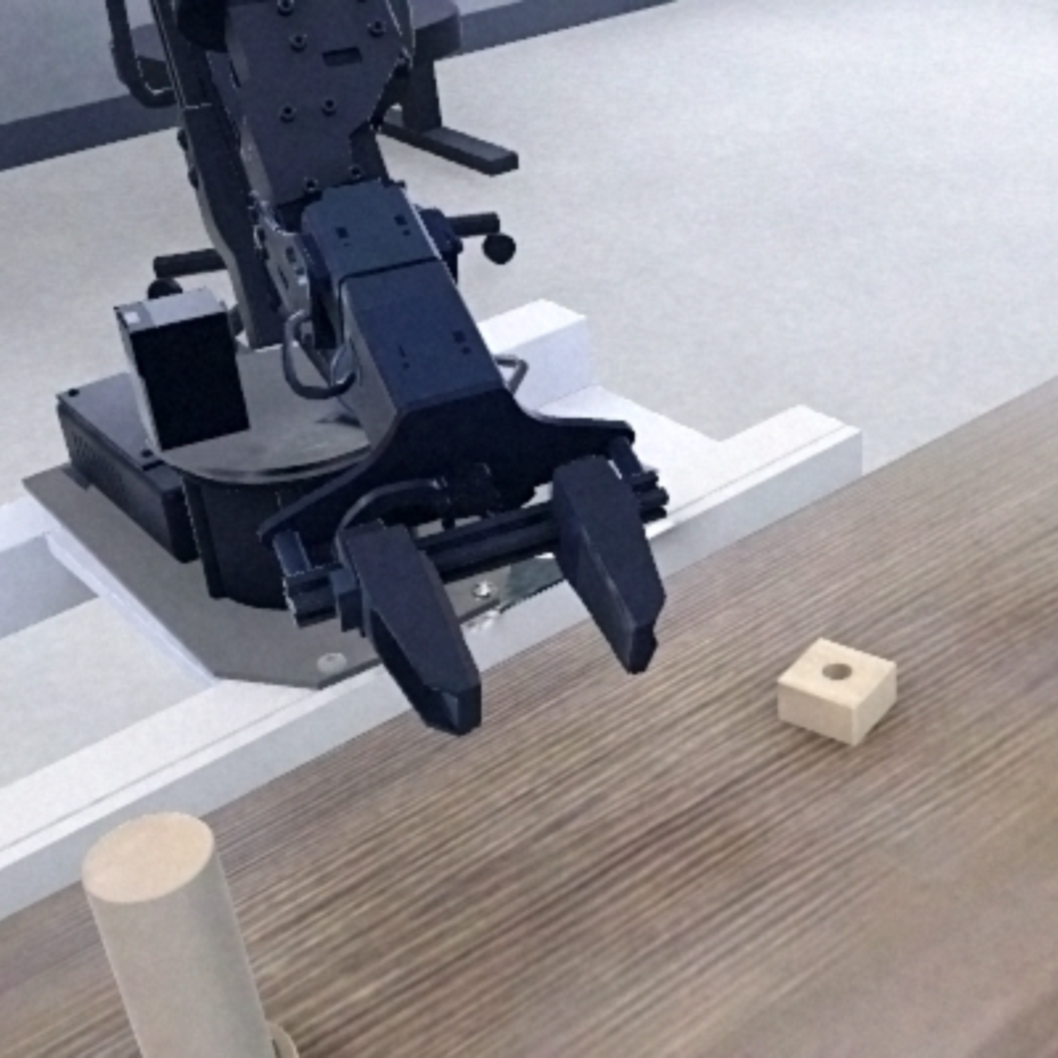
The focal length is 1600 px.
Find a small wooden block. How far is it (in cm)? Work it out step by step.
Pixel: (829, 678)
Opposite edges: (785, 672), (888, 709)
Size in the image = sqrt((888 - 785)^2 + (709 - 672)^2) = 109 px
Real size ≈ 3.6 cm
Depth = focal length * real size / size in the image = 1600 * 3.6 / 109 = 52.8 cm
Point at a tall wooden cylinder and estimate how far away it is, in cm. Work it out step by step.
Pixel: (167, 879)
Opposite edges: (111, 964), (237, 928)
Size in the image = sqrt((237 - 111)^2 + (964 - 928)^2) = 131 px
Real size ≈ 2.8 cm
Depth = focal length * real size / size in the image = 1600 * 2.8 / 131 = 34.2 cm
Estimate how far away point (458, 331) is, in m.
0.404
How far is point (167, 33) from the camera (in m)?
0.569
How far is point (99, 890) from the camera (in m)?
0.355
